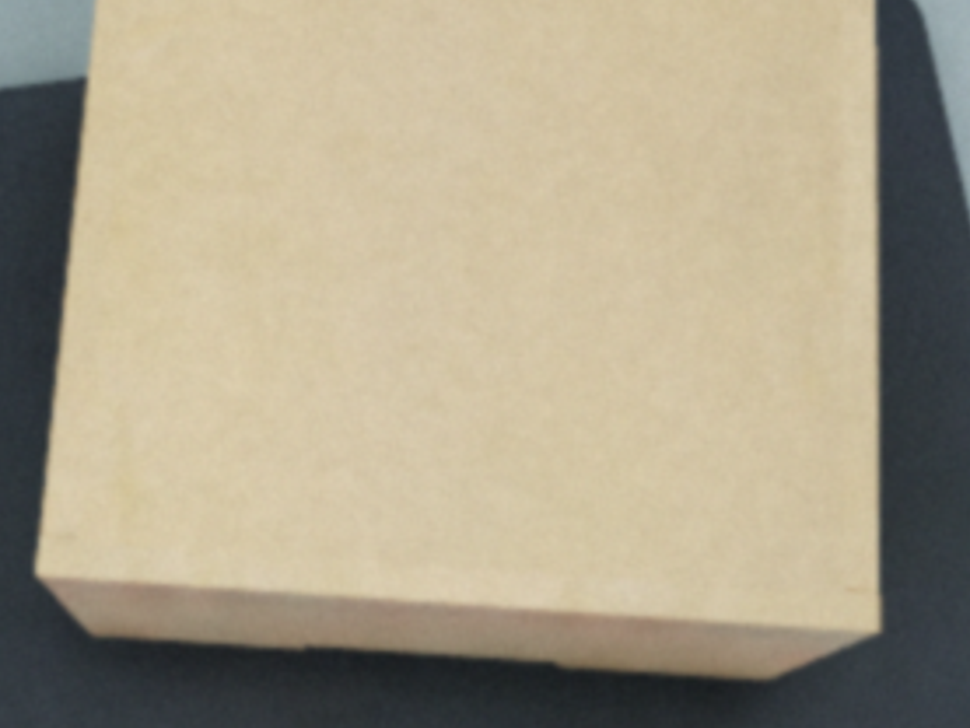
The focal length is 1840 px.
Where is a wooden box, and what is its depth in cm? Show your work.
Location: (583, 376)
Opposite edges: (70, 245), (878, 299)
Size in pixels = √((878 − 70)² + (299 − 245)²) = 810 px
Physical size ≈ 12.3 cm
Depth = focal length × physical size / size in pixels = 1840 × 12.3 / 810 = 27.9 cm
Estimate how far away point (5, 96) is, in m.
0.357
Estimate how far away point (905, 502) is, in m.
0.346
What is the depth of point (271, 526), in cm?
26.9
